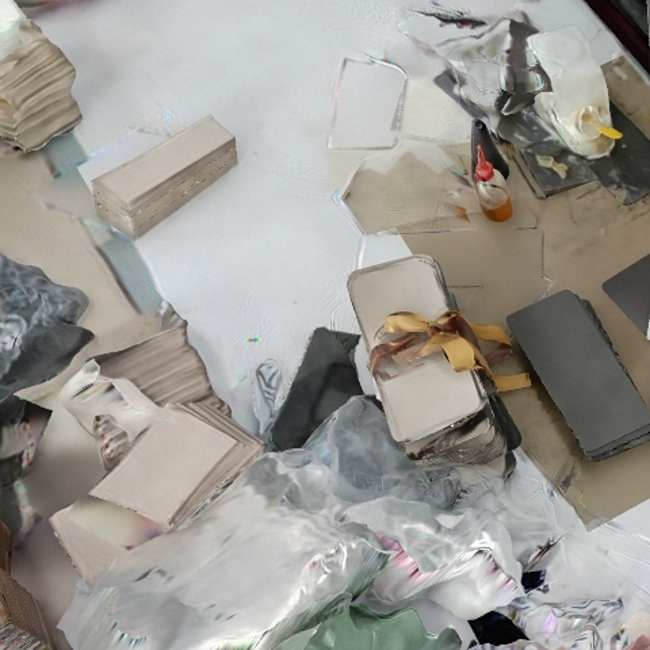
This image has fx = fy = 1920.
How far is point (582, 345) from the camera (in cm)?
291.4
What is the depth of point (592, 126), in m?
3.198
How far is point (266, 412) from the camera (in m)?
2.944
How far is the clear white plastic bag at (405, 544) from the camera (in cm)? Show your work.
True span ≈ 23.0 cm
Opposite edges: (376, 601), (448, 463)
Apparent span = √((448 - 376)² + (601 - 463)²) = 156 px
Depth = focal length · true span / apparent span = 1920 · 23.0 / 156 = 283.1 cm
